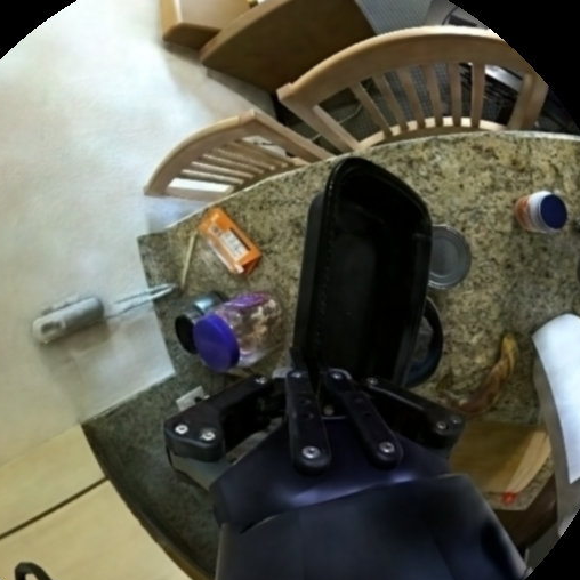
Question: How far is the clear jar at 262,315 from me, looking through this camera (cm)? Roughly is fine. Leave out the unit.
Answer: 49

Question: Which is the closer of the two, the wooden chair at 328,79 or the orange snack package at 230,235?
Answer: wooden chair

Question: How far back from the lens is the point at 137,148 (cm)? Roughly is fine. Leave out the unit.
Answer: 66

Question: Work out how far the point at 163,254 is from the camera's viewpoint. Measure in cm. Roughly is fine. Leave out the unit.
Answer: 74

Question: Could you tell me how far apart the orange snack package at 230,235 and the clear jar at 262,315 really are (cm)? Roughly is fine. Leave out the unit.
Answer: 21

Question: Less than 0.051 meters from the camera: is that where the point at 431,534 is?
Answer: yes

